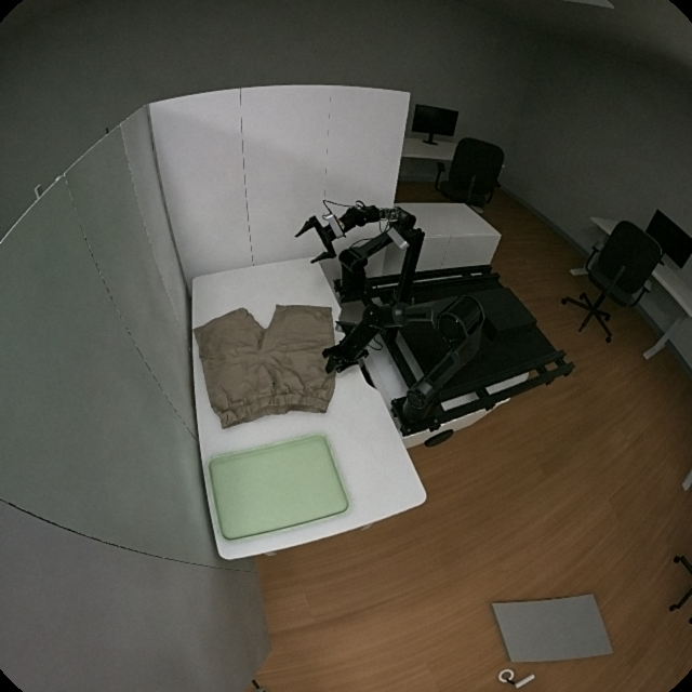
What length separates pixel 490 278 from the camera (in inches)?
59.88

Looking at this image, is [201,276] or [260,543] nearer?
[260,543]

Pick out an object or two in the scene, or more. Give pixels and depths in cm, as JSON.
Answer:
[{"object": "khaki garment", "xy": [288, 356], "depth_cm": 110.8}, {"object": "green tray", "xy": [277, 497], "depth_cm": 80.7}, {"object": "gray rectangular sheet", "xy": [533, 633], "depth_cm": 96.6}]

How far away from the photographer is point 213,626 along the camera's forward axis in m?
0.499

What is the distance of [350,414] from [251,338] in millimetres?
453

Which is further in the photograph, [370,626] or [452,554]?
[452,554]

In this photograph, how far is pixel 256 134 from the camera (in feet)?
3.362

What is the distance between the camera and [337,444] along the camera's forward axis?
3.055 ft

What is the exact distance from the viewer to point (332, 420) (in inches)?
38.73

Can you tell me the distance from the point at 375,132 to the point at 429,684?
2.432 meters

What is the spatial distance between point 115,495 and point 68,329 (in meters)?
0.233

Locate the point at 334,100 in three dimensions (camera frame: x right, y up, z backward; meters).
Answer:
(-0.043, 0.940, -1.001)

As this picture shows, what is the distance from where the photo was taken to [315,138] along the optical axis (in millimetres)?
1109

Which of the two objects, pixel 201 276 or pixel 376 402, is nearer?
pixel 376 402

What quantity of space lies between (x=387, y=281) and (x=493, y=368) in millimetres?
592

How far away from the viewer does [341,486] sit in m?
0.842

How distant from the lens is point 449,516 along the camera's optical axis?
143.3cm

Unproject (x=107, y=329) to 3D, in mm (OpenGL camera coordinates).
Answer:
(-393, 28, -438)
